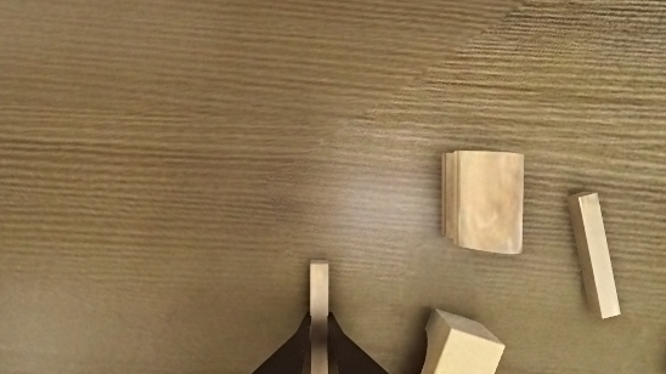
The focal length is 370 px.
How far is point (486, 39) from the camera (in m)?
0.195
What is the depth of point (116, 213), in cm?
20.5
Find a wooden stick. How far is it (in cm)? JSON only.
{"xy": [605, 284], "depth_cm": 19.9}
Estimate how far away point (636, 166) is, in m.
0.202
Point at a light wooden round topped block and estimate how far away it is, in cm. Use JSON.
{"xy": [474, 209], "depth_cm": 17.7}
